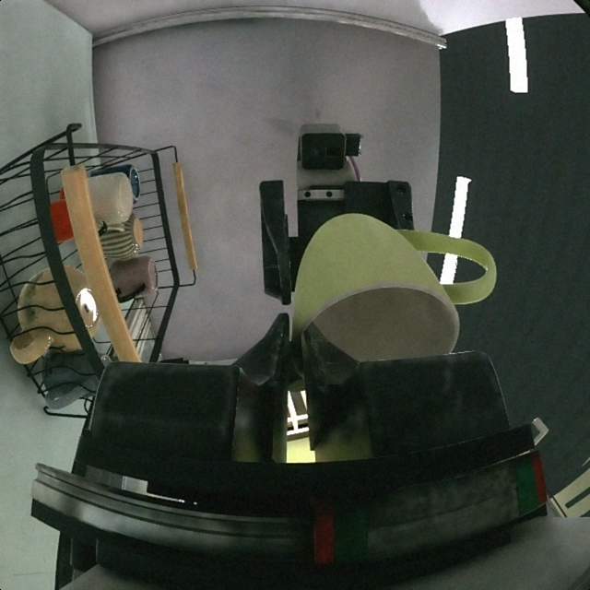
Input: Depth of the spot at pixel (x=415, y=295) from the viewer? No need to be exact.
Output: roughly 17 centimeters
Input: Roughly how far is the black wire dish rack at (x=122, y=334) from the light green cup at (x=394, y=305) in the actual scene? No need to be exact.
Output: roughly 21 centimeters
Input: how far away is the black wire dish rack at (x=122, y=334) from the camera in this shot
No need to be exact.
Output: roughly 20 centimeters
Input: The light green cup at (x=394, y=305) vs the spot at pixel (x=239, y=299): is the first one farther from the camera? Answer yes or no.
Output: no
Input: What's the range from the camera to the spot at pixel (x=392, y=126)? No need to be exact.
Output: roughly 66 centimeters
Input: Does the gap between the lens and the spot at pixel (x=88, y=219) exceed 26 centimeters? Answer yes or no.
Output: no
